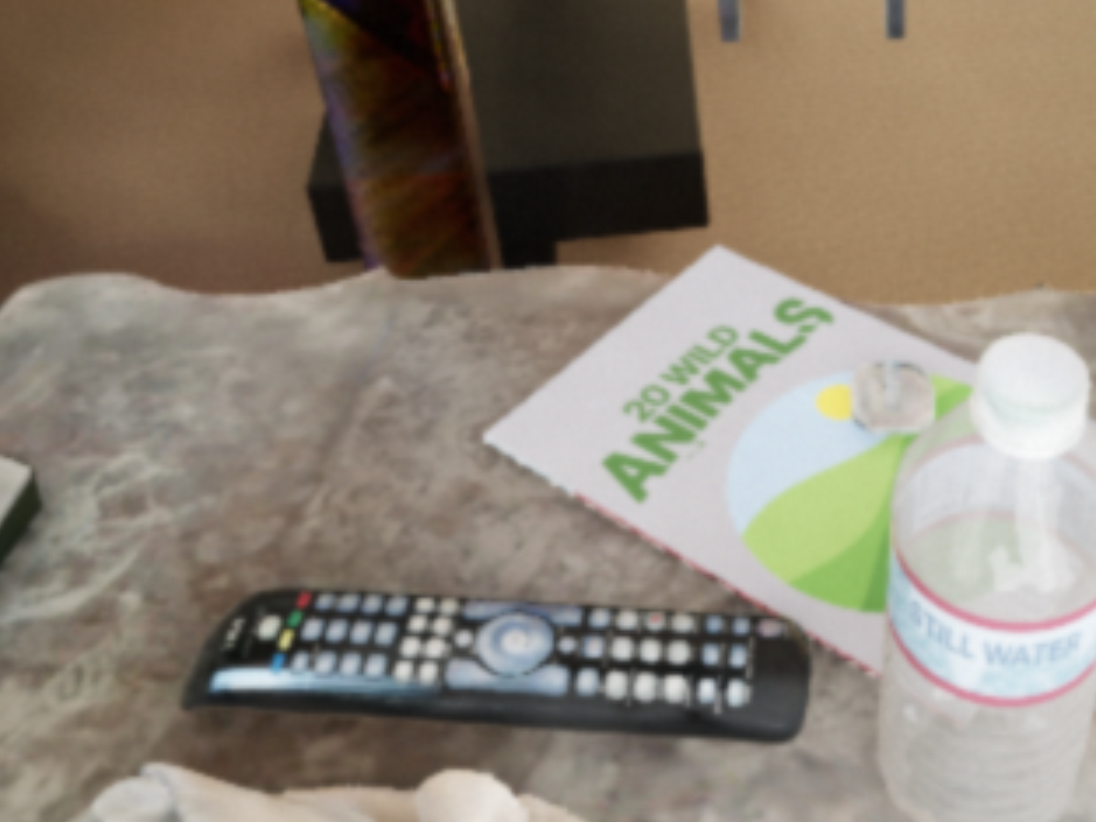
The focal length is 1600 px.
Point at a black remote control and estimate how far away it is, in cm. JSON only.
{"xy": [667, 652], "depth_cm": 53.1}
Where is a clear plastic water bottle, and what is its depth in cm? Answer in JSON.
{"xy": [1017, 599], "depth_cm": 40.4}
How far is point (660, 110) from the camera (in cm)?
150.0
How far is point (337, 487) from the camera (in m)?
0.639
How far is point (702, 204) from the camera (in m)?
1.479
